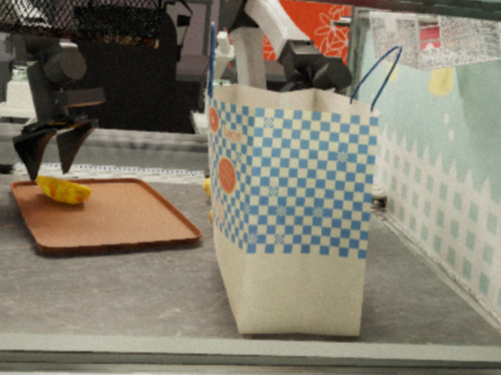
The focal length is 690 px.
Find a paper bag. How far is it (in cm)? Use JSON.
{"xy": [295, 216], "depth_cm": 81.6}
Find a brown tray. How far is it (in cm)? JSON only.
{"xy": [72, 227], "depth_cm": 112.9}
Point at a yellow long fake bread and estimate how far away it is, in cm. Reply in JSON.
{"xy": [68, 192], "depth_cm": 123.4}
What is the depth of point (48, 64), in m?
1.234
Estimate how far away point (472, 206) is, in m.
1.154
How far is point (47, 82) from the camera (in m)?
1.260
